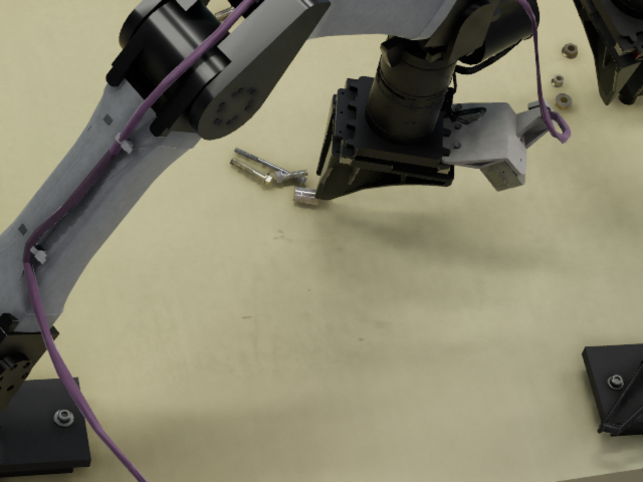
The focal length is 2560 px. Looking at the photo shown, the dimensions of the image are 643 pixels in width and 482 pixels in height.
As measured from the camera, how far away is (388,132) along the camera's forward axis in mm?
2005

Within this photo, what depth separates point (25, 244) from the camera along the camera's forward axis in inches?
69.60

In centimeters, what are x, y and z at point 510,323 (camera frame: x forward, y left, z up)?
(208.8, -15.4, -6.8)

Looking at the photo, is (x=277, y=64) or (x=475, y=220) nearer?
(x=277, y=64)

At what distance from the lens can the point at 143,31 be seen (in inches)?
67.97

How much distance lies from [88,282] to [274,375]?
16.6cm

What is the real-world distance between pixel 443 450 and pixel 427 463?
0.019m

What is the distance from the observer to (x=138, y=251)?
206.2cm

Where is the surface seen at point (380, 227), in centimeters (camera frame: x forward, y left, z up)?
(212.2, -4.9, 1.1)

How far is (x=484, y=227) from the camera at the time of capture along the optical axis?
2.142m

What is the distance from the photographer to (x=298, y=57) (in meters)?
2.216

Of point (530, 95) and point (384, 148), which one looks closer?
point (384, 148)

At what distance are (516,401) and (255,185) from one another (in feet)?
0.935

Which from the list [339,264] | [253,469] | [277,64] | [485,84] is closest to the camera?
[277,64]

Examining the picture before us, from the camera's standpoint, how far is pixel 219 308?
6.703 feet

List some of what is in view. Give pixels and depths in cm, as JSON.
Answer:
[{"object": "thick silver bolt", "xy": [268, 180], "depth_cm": 211.7}, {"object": "silver socket", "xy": [305, 198], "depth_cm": 211.3}]

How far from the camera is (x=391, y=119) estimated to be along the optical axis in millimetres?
1993

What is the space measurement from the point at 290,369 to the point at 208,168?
204 mm
